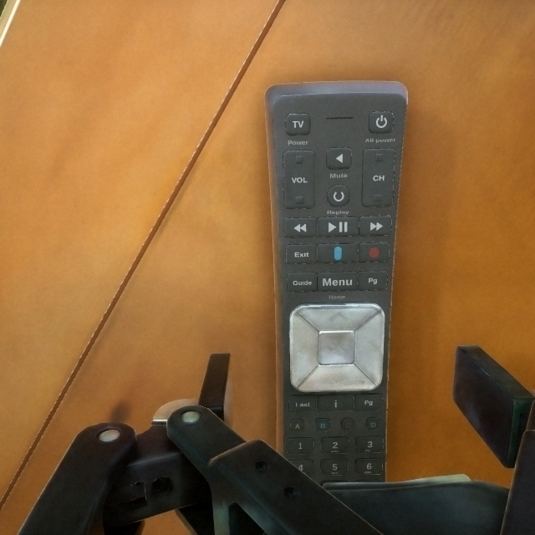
Does the TCP fall short of point (118,329) after 0.04 m along its heading?
no
Does the TCP fall short of point (3,182) after 0.05 m along its heading?
no
Does the TCP fall short of point (349,22) after 0.051 m along its heading?
no
What's the horizontal offset of point (118,329) from the tool tip in this view in meters? Digits only. Positive means left.
+0.089
Give the horizontal offset in the image from the fingertips to point (349,22). Answer in meters. Digits only. Use signs: + is left.
-0.003
on the wrist cam picture how far up or down is point (349,22) from where the fingers aim
Answer in meters. Digits only. Count down as positive.
-0.119
Work out how far left or right point (3,182) is from the claw. Answer in meters. Digits only. Count left as positive.
+0.129
